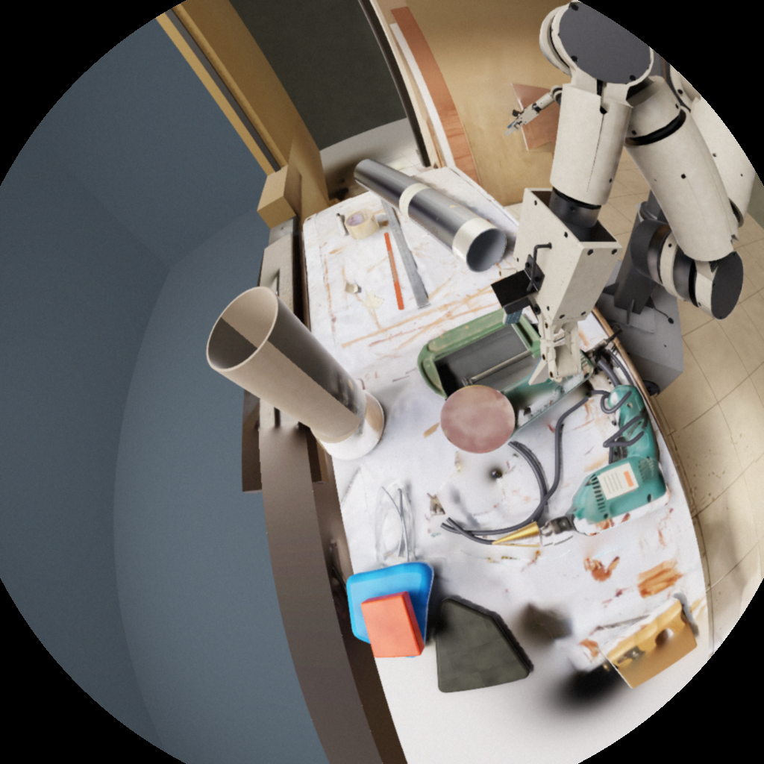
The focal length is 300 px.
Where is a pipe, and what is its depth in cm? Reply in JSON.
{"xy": [304, 386], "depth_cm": 31.5}
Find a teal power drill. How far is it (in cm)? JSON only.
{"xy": [633, 496], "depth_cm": 27.1}
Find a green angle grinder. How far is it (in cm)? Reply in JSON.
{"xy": [499, 421], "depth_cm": 34.4}
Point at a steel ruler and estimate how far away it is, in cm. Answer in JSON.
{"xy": [412, 274], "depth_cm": 63.6}
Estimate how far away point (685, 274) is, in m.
0.168
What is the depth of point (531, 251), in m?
0.205
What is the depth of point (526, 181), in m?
1.542
